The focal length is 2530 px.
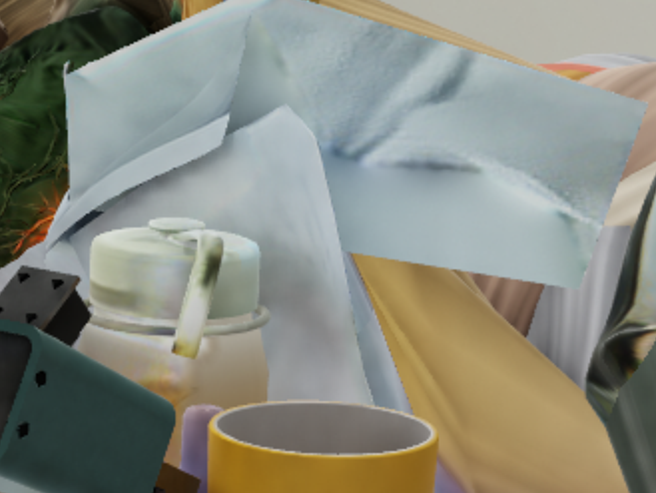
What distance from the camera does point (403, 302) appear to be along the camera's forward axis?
45.63 inches

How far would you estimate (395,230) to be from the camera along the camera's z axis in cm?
102.2

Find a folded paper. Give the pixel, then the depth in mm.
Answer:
(533, 182), 1007 mm

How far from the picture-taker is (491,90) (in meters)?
1.019

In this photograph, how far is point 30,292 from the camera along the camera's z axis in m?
0.870

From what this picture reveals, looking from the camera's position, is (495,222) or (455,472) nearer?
(495,222)

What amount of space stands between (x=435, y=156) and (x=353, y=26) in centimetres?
6.4

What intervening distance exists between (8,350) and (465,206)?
11.43 inches

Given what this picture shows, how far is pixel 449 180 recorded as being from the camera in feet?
3.340

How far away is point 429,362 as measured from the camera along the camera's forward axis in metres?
1.164

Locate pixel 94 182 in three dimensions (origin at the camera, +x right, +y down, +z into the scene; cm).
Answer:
(-9.8, -2.7, 106.4)

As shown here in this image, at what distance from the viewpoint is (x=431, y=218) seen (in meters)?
1.018

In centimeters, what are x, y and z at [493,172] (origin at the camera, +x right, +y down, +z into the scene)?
(6.6, -3.0, 101.3)

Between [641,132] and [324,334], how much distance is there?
32.6 centimetres

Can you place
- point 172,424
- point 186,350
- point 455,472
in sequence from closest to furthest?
point 172,424
point 186,350
point 455,472

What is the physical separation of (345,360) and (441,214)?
0.242 ft

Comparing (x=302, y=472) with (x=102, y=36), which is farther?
(x=102, y=36)

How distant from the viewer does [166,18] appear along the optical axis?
3.955 ft
